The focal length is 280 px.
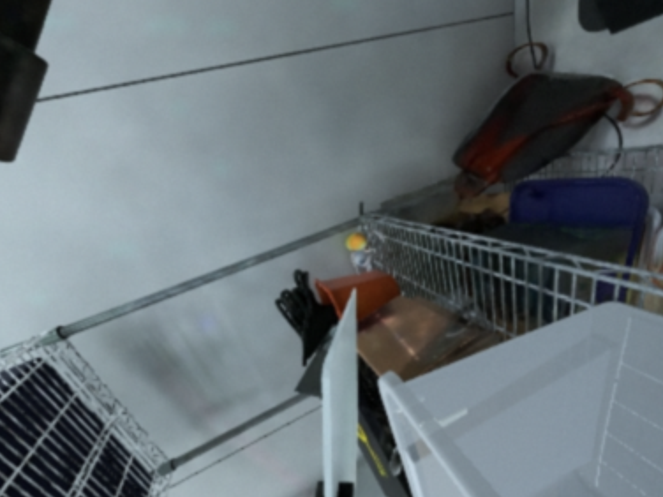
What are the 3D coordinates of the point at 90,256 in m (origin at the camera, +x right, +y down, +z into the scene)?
(-0.579, 0.028, 0.747)

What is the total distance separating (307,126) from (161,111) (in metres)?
0.346

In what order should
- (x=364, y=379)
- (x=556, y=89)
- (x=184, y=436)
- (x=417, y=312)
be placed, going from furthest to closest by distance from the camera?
1. (x=184, y=436)
2. (x=556, y=89)
3. (x=364, y=379)
4. (x=417, y=312)

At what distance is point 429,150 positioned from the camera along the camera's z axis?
960mm

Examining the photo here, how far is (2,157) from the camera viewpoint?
0.156m

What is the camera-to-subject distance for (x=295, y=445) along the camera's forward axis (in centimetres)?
107.2

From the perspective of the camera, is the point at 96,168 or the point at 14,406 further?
the point at 96,168

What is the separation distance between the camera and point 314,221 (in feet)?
2.935

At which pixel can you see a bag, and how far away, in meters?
[570,111], 0.749 meters

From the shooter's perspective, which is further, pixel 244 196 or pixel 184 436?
pixel 184 436

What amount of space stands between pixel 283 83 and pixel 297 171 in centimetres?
21.5

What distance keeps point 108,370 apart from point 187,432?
12.86 inches

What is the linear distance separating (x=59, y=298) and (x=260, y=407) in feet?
2.156

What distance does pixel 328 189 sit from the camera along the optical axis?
2.907ft

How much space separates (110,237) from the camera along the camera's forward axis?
0.750m

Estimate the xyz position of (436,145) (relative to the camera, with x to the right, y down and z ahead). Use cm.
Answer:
(37.0, -34.2, 96.3)

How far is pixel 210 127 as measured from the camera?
2.508 feet

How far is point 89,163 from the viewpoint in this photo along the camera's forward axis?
711 mm
